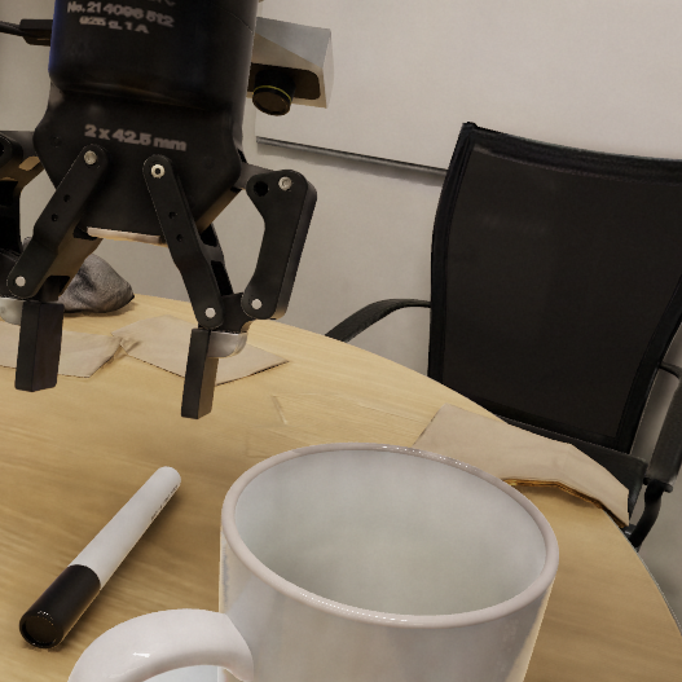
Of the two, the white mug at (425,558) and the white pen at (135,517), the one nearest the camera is the white mug.
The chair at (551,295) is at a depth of 123.3 cm.
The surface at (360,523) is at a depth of 24.3 cm.
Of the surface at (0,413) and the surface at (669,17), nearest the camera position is the surface at (0,413).
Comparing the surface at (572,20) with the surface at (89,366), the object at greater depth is the surface at (572,20).
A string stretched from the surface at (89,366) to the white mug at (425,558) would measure 43.1 cm.
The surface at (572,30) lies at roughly 123.7 cm from the camera.
